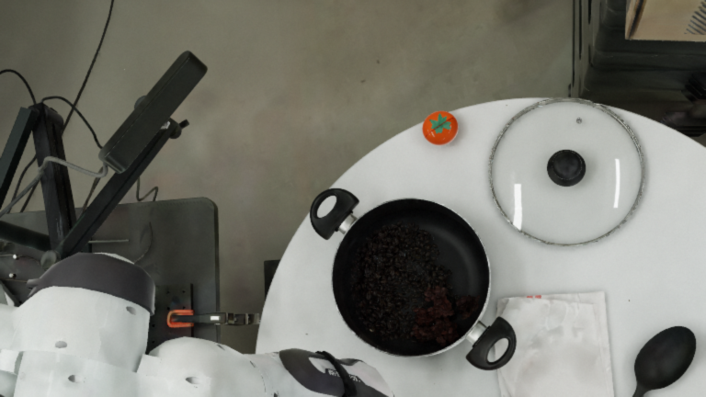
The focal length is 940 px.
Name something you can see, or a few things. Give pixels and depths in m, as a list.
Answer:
- black pot (466, 266): 1.525 m
- black serving spoon (669, 349): 1.441 m

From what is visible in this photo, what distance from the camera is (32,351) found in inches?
33.62

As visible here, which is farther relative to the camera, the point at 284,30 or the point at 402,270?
the point at 284,30

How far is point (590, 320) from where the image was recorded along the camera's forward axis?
146.6 centimetres

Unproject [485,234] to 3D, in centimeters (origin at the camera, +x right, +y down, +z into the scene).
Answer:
(21.6, 5.9, 153.3)

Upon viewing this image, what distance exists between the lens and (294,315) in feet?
5.13

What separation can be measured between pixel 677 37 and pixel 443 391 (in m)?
0.64

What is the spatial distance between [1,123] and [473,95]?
1270mm

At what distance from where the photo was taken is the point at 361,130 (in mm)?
2370

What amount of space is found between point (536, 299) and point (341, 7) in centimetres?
120.1

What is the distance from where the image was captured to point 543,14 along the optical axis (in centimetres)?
234.4

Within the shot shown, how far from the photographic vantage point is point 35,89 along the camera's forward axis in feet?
8.38

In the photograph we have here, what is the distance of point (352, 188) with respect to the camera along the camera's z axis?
1587 mm

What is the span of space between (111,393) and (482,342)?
68.5 centimetres

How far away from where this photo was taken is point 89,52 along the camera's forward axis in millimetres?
2546

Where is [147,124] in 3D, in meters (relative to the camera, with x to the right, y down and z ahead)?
(-0.253, -0.091, 1.161)

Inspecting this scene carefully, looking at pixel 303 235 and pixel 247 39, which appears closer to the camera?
pixel 303 235

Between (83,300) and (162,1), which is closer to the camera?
(83,300)
